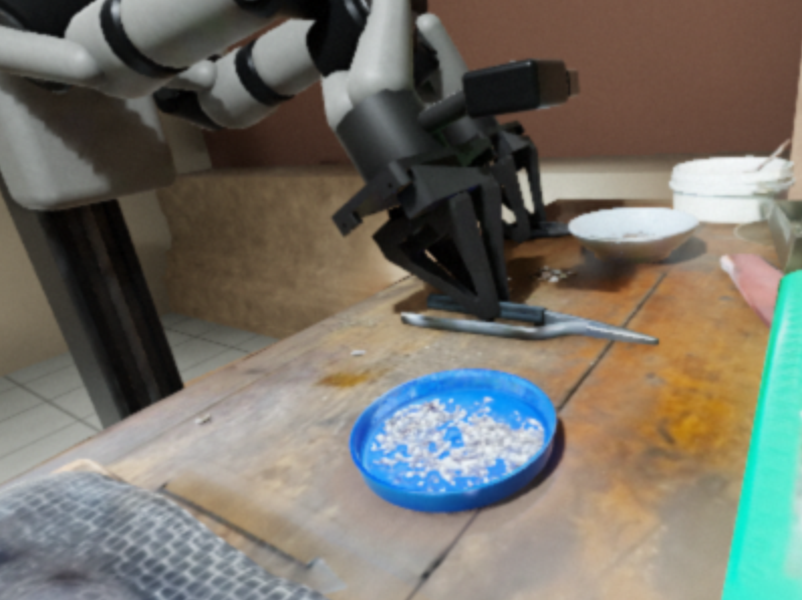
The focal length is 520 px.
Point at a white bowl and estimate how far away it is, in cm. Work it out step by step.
Position in the image: (605, 248)
Endpoints: (574, 235), (688, 235)
Size in the image = 688 - 574 = 114 px
Physical size ≈ 8.3 cm
Distance from the camera = focal length × physical size / size in the image = 520 × 8.3 / 114 = 37.9 cm
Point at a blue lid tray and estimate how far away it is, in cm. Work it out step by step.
Position in the image: (500, 407)
Endpoints: (353, 461), (555, 420)
Size in the image = √((555 - 353)² + (461 - 420)²) = 206 px
Physical size ≈ 8.3 cm
Distance from the camera = focal length × physical size / size in the image = 520 × 8.3 / 206 = 21.0 cm
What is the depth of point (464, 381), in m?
0.249
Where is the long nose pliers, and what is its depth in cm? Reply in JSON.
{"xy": [508, 311], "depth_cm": 31.7}
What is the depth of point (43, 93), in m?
0.569
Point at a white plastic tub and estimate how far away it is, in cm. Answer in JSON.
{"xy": [704, 190], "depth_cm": 47.2}
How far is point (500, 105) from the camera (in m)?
0.254
